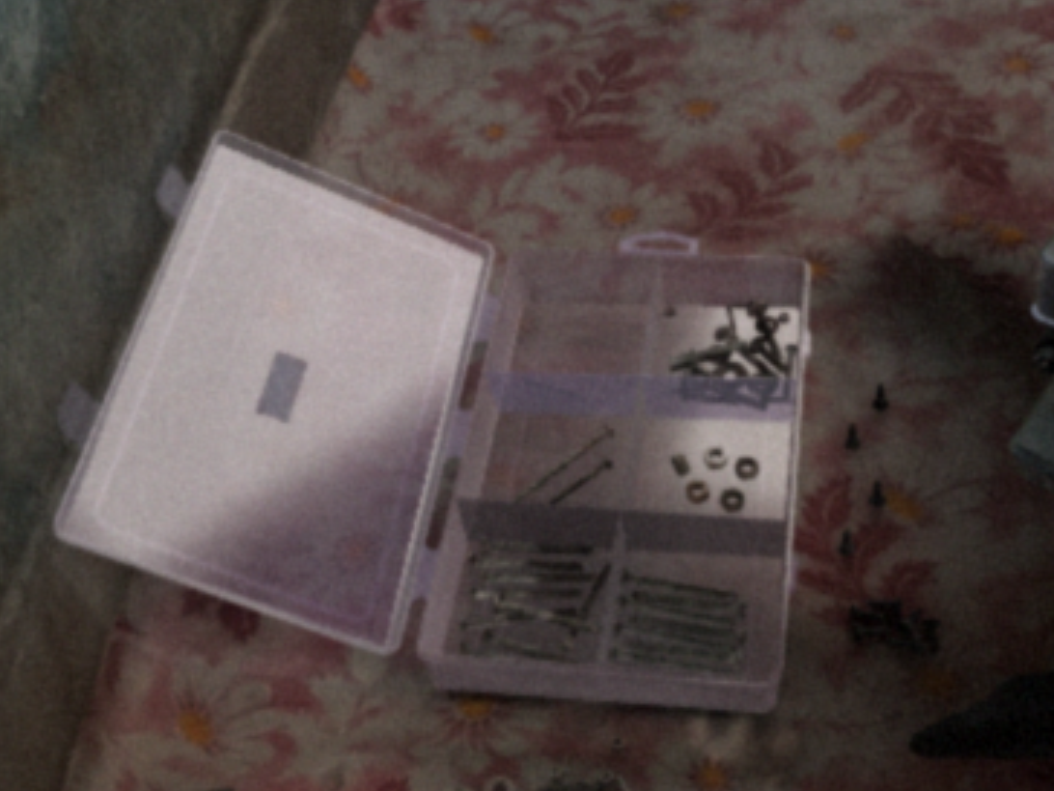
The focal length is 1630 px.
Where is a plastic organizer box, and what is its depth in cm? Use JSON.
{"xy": [360, 323], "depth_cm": 79.8}
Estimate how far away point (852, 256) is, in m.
0.866
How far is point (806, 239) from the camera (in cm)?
87.9
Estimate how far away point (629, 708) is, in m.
0.703
